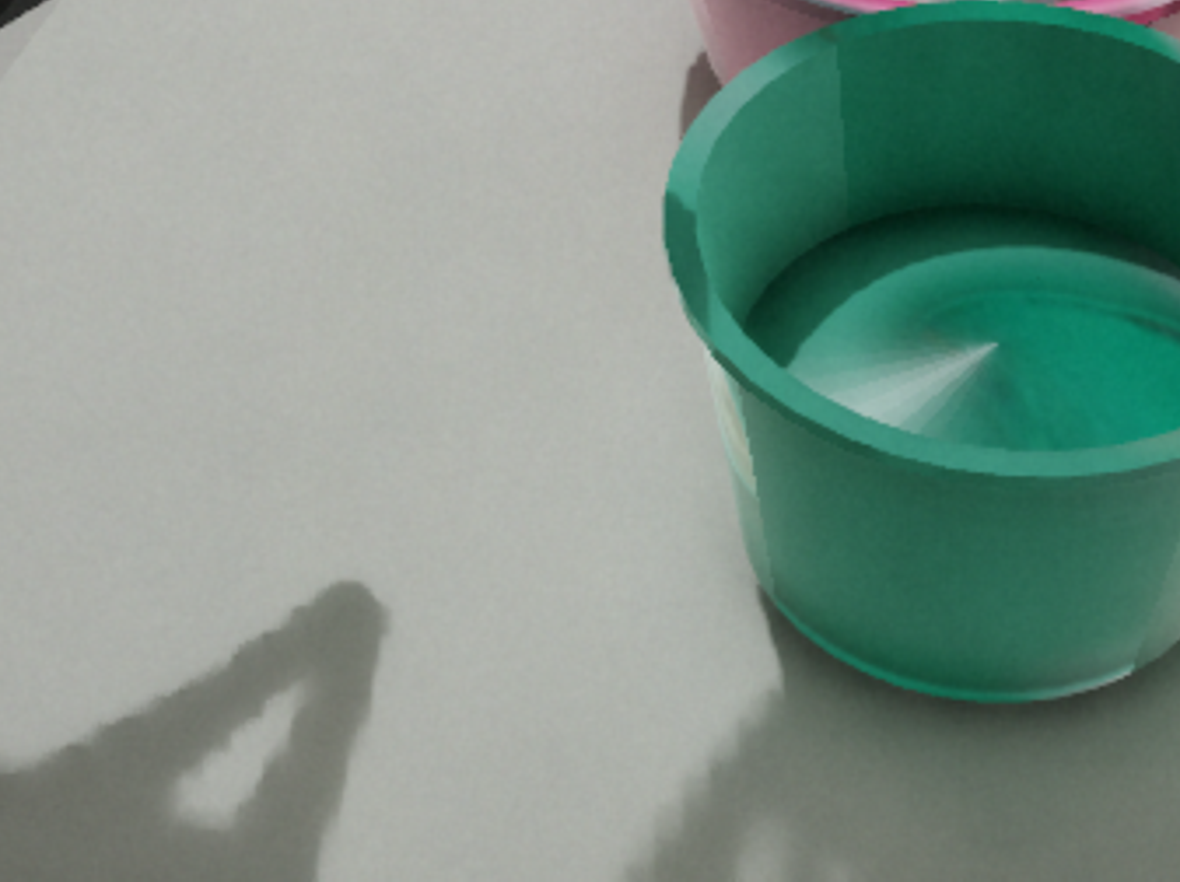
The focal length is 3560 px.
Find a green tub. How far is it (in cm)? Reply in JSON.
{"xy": [985, 390], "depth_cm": 66.7}
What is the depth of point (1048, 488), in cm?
60.6
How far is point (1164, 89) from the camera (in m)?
0.694
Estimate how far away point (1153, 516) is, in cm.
62.7
